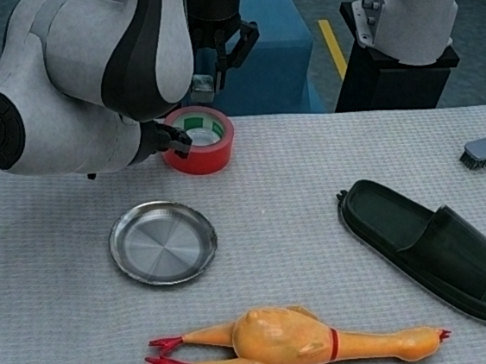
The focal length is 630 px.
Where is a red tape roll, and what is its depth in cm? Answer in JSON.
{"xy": [194, 118], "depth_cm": 93.5}
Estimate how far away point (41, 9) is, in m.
0.56
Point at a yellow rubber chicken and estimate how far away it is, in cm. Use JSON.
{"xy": [270, 327], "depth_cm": 66.0}
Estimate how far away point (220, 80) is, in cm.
84.6
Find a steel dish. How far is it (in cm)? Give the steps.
Position in the image: (181, 248)
Edges: (108, 242), (218, 242)
Span in the image = 218 − 108 = 110 px
Actual span ≈ 13.7 cm
Distance from the camera = focal length × actual span / span in the image = 630 × 13.7 / 110 = 78.5 cm
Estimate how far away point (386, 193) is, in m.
0.88
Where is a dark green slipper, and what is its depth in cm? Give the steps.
Position in the image: (415, 246)
Edges: (411, 279), (460, 216)
Span in the image = √((460 − 411)² + (279 − 216)²) = 80 px
Actual span ≈ 10.2 cm
Distance from the camera = focal length × actual span / span in the image = 630 × 10.2 / 80 = 80.3 cm
